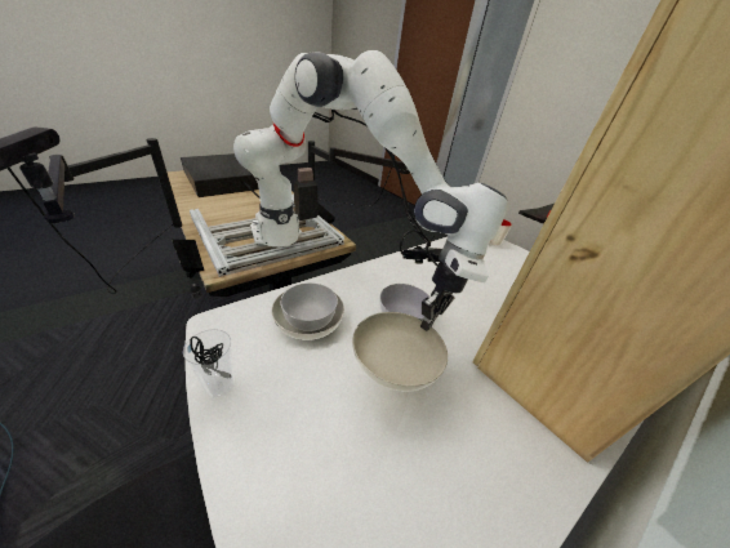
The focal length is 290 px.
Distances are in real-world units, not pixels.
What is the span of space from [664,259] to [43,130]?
108.1 cm

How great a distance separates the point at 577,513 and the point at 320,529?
488 millimetres

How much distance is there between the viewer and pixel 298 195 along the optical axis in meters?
1.205

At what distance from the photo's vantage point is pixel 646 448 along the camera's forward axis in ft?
2.633

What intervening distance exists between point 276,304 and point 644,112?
87.9cm

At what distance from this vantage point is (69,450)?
3.709 feet

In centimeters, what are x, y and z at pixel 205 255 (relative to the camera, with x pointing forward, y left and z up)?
(104.7, 60.0, 7.0)

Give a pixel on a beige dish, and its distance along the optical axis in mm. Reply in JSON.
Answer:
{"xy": [401, 366], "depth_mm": 670}

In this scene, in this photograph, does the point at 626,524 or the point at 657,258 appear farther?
the point at 626,524

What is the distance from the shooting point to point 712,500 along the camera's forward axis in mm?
366

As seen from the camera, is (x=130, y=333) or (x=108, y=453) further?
(x=130, y=333)

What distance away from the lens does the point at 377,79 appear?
1.911 feet

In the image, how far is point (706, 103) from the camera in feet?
1.290

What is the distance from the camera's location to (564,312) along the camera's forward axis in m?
0.603

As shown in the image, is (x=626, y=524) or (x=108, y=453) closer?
(x=626, y=524)

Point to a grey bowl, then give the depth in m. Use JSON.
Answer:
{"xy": [303, 313], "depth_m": 0.904}

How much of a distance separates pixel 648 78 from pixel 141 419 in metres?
1.891

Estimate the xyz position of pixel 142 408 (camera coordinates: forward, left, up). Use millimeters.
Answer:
(1301, 1046, -623)

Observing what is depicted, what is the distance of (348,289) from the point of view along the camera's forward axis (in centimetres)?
104.0
